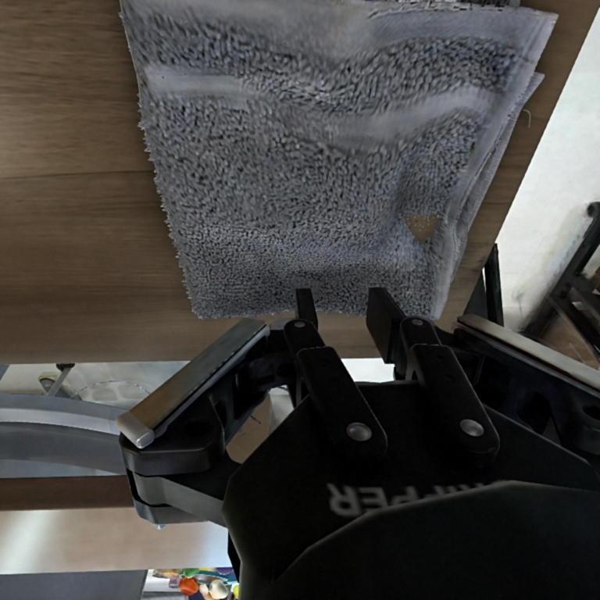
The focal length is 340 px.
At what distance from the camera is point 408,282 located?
0.22m

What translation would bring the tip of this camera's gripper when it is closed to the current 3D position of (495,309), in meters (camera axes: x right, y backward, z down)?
(0.110, -0.053, 0.004)

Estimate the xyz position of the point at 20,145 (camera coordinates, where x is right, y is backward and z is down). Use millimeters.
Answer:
(-143, -177, -79)

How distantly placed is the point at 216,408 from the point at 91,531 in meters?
0.16

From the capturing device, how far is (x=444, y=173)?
19.0 cm

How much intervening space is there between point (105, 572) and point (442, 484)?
2.884 ft

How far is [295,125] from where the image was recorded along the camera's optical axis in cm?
15.5

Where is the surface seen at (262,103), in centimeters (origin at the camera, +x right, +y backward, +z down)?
(-1.6, -14.9, -8.5)

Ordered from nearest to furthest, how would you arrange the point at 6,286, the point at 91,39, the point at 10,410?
the point at 91,39
the point at 6,286
the point at 10,410

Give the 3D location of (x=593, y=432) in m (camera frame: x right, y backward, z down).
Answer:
(0.071, -0.083, 0.032)

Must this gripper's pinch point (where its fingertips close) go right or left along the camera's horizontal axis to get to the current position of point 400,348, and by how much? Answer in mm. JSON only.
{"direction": "right", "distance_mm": 19}

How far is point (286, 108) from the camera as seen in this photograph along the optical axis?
15.1 centimetres

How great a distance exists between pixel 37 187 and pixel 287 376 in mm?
180

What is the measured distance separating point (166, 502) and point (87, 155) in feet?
0.58

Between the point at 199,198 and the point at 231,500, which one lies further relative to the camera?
the point at 199,198

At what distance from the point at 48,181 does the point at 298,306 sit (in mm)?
159

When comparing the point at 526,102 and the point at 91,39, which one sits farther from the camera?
the point at 526,102

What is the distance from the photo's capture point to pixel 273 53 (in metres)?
0.14

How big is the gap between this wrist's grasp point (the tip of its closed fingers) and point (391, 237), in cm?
6.3

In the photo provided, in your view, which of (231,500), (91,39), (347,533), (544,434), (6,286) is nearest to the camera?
(347,533)

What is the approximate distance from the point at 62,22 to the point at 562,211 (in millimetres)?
1211

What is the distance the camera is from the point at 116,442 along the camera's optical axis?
899mm

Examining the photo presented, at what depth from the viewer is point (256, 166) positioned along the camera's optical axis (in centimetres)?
16.5

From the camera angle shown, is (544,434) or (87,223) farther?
(87,223)

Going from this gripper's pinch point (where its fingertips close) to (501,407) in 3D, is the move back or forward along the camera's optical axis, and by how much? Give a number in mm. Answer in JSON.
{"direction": "back", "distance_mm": 55}

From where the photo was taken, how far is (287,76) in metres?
0.14

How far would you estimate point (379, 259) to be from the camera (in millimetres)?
213
